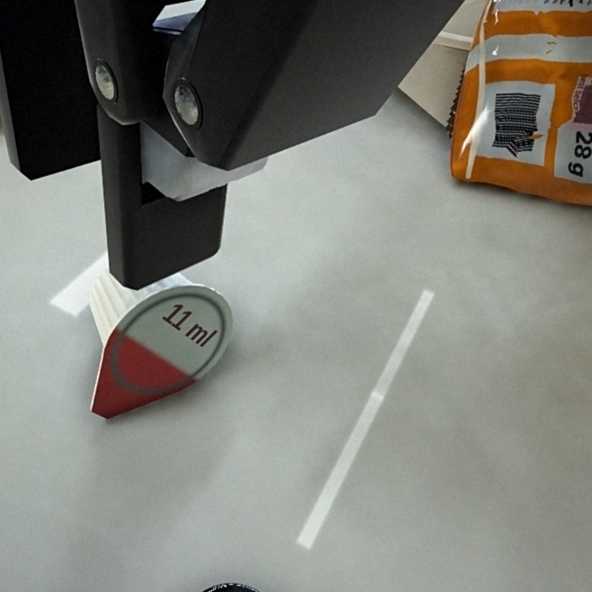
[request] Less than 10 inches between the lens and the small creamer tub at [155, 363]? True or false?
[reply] True
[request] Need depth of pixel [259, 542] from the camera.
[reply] About 6.0 inches
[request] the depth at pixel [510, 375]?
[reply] About 8.0 inches
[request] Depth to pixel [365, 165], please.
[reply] About 10.7 inches
